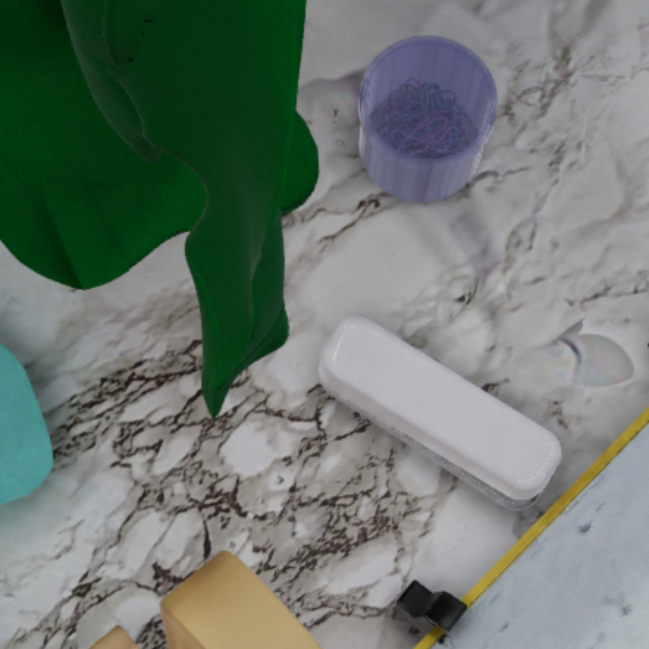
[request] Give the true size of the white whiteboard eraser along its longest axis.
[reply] 107 millimetres
